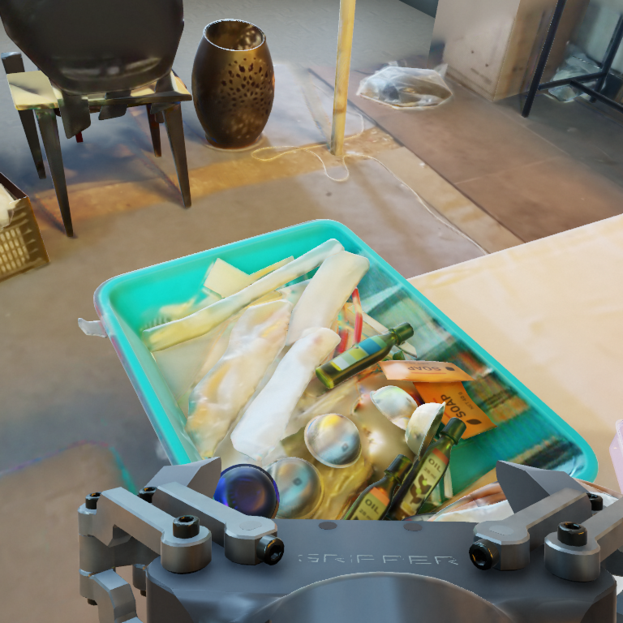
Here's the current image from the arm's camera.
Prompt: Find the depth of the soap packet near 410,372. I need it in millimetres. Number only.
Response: 581

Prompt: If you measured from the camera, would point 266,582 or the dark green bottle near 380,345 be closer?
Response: point 266,582

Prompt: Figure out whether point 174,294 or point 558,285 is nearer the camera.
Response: point 174,294

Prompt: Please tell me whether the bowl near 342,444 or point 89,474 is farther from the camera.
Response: point 89,474

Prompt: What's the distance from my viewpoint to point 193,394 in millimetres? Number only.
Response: 568

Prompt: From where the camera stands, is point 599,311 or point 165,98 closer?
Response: point 599,311

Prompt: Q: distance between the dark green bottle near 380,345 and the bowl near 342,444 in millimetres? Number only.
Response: 121

